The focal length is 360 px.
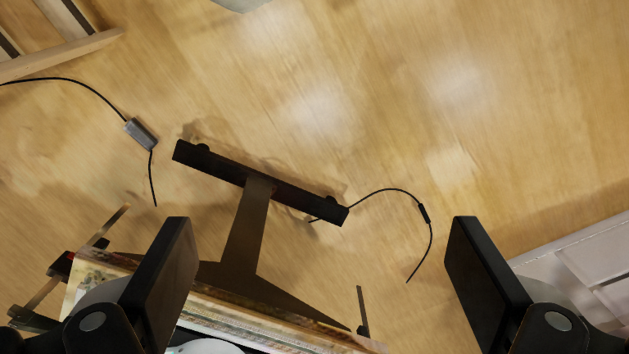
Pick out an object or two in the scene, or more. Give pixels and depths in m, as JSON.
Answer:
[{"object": "power brick", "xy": [138, 133], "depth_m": 1.245}, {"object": "ladder", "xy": [74, 36], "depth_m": 1.044}]

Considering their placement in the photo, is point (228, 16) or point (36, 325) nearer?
point (36, 325)

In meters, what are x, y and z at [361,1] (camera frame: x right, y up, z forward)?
(0.143, 0.532, 1.104)

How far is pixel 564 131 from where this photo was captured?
1282 millimetres

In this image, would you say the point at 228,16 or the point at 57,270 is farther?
the point at 228,16

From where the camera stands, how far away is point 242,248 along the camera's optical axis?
86.8cm

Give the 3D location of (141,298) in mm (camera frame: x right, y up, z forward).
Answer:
(-41, -29, 87)

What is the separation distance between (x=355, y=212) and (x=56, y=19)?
3.700 ft

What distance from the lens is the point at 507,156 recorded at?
1.321 metres

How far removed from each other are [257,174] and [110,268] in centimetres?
62.7

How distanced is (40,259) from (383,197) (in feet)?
4.667

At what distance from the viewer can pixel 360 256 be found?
59.25 inches

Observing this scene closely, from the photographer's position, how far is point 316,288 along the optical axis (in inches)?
62.03

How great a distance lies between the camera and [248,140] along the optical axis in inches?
50.79

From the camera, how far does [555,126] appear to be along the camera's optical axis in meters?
1.274

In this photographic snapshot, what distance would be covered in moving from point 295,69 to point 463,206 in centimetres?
81.9

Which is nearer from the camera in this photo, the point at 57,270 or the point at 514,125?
the point at 57,270

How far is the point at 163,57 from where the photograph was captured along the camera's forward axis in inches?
46.07
